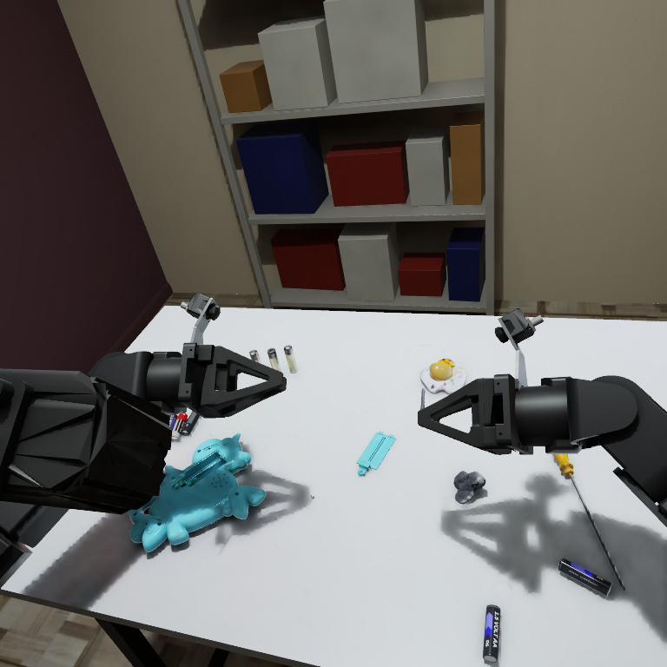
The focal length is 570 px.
depth of the turquoise toy animal at x=216, y=485 (cm): 73.3
the turquoise battery cover at x=369, y=454 camera range (cm): 76.5
measured depth of the yellow screwdriver at x=564, y=462 (cm): 68.8
point x=308, y=361 distance from viewpoint (cm): 94.9
distance camera to point x=38, y=638 (cm): 162.7
point x=34, y=247 distance to camera (cm): 220.1
the turquoise battery cover at x=369, y=454–the yellow screwdriver at x=564, y=462 distance (cm): 24.1
closer: point x=249, y=570 or point x=384, y=228: point x=249, y=570
